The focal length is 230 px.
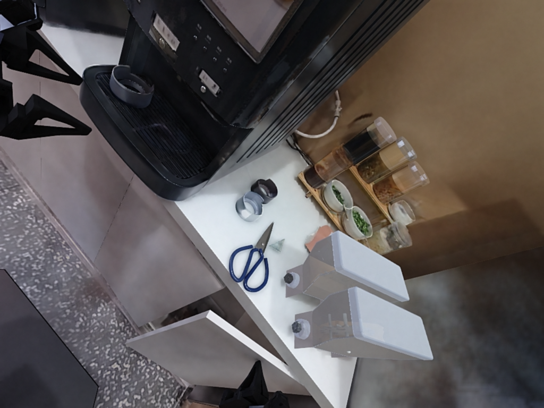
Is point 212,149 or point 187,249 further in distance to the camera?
point 187,249

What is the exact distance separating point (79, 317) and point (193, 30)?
48.09 inches

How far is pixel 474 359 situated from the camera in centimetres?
44.5

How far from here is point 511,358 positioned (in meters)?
0.411

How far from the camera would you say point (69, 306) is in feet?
3.218

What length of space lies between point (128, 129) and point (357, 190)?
0.786m

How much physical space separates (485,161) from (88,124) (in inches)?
43.39

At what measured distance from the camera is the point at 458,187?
753mm

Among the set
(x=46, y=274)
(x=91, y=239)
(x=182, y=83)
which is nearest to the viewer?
(x=182, y=83)

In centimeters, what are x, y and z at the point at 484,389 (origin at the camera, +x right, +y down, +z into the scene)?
(36.7, 31.9, 39.9)

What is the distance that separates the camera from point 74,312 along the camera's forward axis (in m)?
0.983

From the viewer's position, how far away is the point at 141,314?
0.936 meters

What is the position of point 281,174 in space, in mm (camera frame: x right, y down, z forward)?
(34, -101, 793)

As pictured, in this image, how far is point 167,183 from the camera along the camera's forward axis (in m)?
0.437

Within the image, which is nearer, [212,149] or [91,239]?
[212,149]

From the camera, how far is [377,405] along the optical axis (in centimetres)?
49.0

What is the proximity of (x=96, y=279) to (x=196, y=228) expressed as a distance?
0.931 meters
